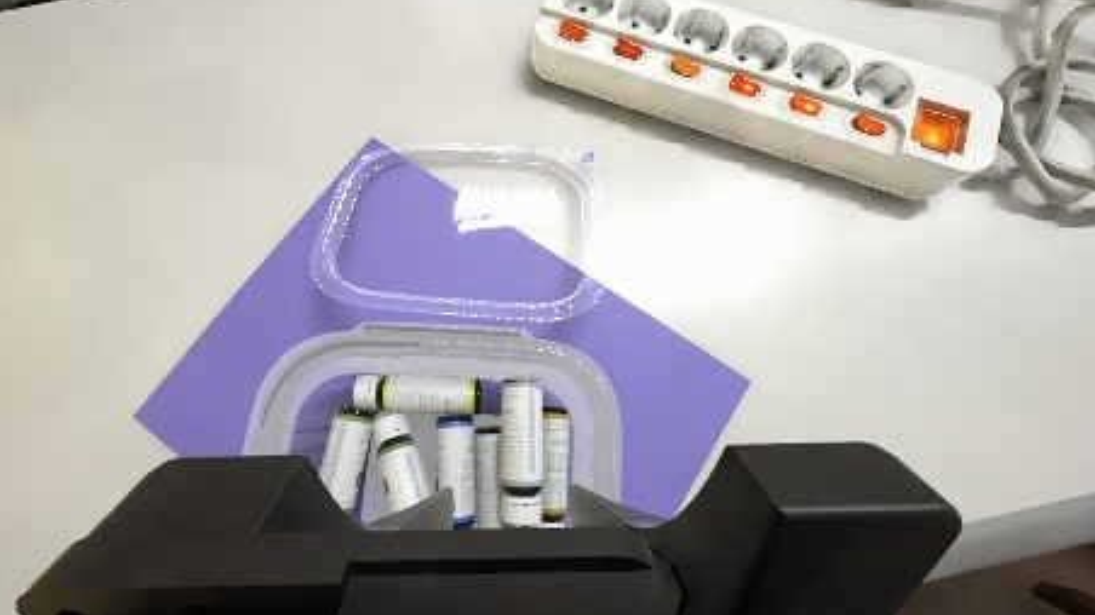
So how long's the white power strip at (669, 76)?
Around 31.6cm
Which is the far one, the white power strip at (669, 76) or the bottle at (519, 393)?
The white power strip
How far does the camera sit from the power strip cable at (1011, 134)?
Around 27.6cm
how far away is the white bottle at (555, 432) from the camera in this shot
Around 23.8cm
